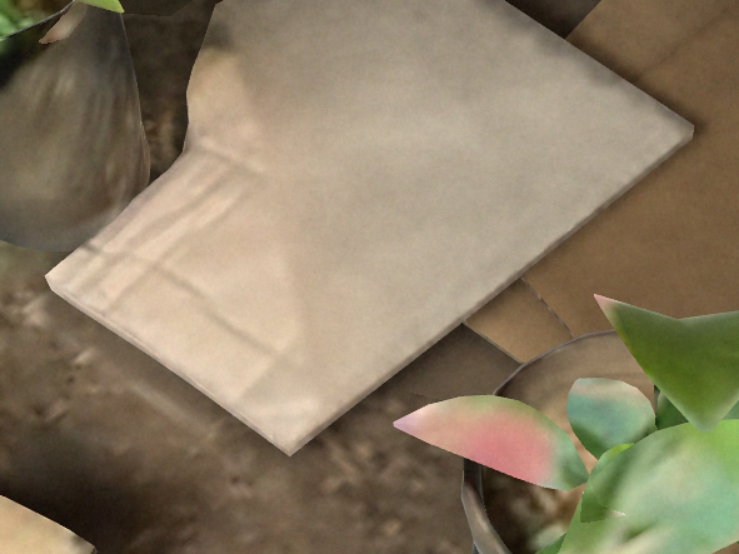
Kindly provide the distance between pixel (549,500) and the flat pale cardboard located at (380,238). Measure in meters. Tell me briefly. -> Around 0.188 m, point to point.
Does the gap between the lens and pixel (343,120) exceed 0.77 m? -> no
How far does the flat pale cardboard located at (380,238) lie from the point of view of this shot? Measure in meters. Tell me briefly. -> Approximately 0.571 m.
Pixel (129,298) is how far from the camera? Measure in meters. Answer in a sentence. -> Pixel (129,298) sits about 0.562 m away.
